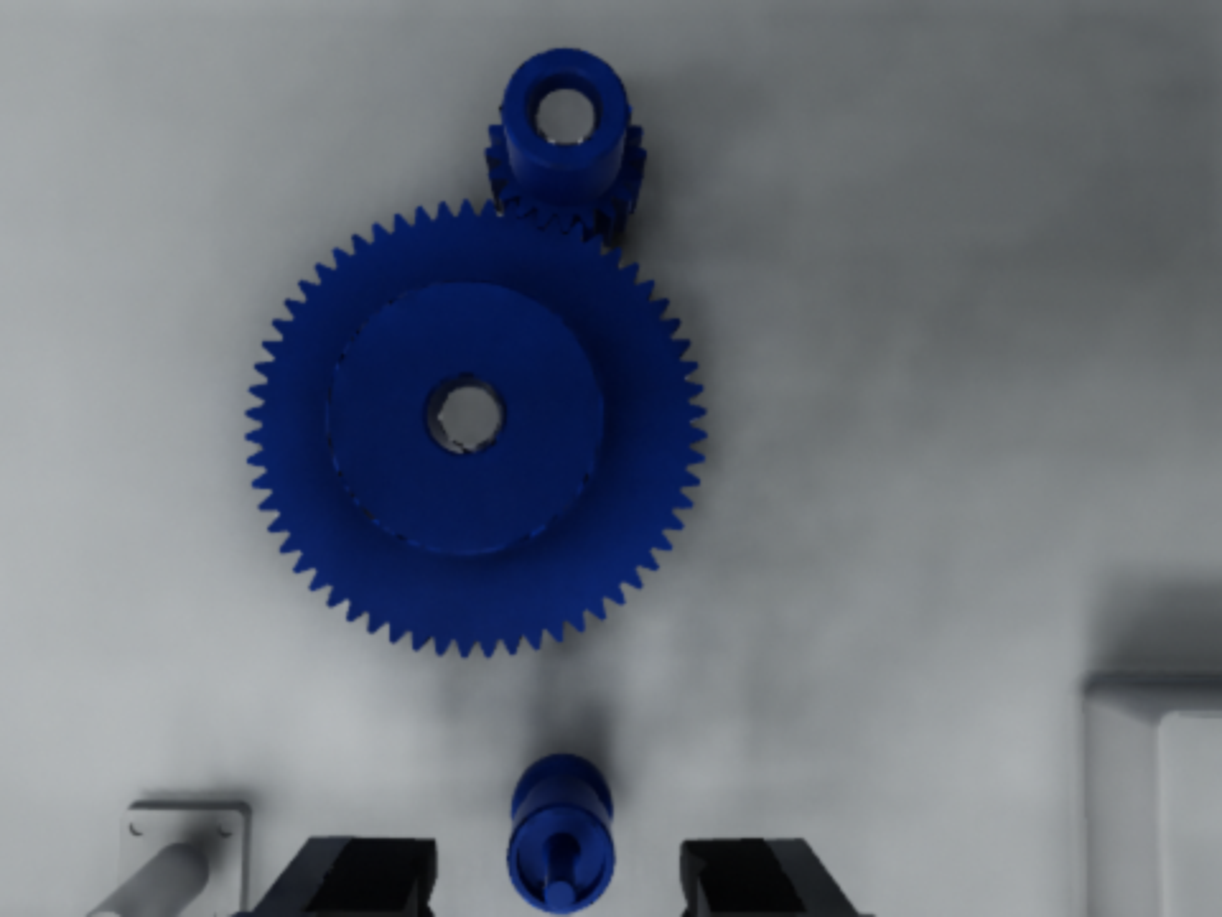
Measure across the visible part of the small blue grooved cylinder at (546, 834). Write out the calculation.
Actual size ≈ 1.3 cm
Edge pixels: (509, 834), (612, 834)
Apparent size = 612 − 509 = 103 px
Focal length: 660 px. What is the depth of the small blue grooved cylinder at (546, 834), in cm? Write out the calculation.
Distance = focal length × actual size ÷ apparent size = 660 × 1.3 ÷ 103 = 8.3 cm
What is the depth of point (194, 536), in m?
0.097
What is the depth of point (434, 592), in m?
0.087
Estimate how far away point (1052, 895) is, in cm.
9.6
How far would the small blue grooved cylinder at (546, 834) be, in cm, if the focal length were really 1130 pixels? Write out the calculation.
Distance = focal length × actual size ÷ apparent size = 1130 × 1.3 ÷ 103 = 14.3 cm
